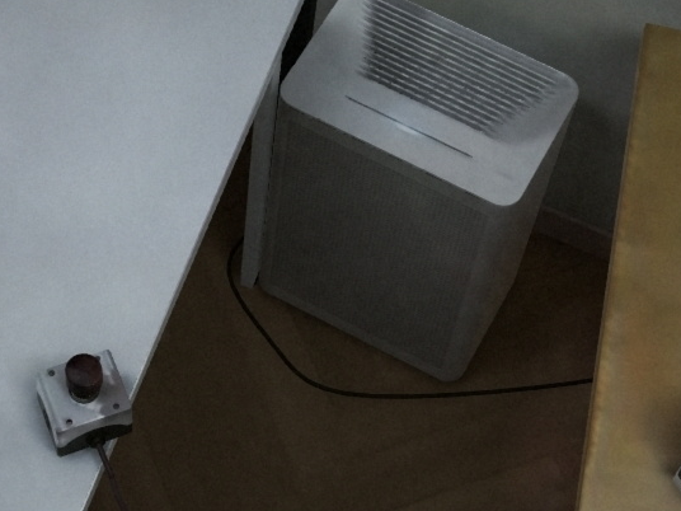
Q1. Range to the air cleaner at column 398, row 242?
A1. roughly 8.3 feet

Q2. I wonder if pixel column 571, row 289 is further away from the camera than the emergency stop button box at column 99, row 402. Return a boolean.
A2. true

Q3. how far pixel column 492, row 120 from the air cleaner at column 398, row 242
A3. roughly 0.7 feet

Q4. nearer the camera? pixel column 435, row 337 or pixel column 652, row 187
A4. pixel column 652, row 187

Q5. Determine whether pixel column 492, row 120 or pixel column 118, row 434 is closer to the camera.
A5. pixel column 118, row 434

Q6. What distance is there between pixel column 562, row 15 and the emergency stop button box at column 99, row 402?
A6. roughly 3.2 feet

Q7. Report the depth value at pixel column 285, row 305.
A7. roughly 9.3 feet

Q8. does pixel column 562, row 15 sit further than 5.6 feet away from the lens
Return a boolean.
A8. true

